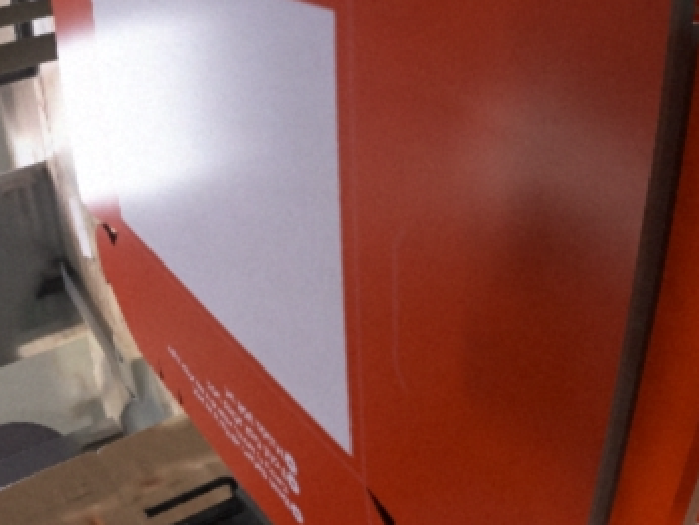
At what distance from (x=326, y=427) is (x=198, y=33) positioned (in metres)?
0.101

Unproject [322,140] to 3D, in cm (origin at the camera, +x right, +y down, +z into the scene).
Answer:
(-0.5, -2.3, 15.2)

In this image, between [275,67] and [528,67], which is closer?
[528,67]

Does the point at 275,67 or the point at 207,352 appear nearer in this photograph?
the point at 275,67

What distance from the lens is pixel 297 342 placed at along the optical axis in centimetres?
19.1

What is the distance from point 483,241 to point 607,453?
0.118ft

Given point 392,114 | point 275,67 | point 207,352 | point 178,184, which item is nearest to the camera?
point 392,114

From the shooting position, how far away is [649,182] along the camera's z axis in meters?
0.086

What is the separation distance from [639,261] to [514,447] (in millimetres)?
46

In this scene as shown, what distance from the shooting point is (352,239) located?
0.153 m

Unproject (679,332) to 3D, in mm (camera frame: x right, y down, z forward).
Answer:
(45, 9, 101)

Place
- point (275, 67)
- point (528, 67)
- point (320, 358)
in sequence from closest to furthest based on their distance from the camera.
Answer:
point (528, 67), point (275, 67), point (320, 358)

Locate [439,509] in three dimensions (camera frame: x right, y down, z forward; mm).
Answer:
(18, 50, 156)

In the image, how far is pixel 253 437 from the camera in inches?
9.68

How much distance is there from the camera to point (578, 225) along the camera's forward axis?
9.9 centimetres

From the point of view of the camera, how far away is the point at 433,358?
141 mm

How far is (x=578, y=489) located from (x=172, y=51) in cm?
15.5

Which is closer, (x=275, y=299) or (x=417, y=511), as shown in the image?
(x=417, y=511)

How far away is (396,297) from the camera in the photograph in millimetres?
145

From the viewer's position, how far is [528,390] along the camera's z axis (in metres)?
0.118

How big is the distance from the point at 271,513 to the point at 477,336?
6.19 inches

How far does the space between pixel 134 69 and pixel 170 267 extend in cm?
6.7

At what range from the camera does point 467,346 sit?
0.130m
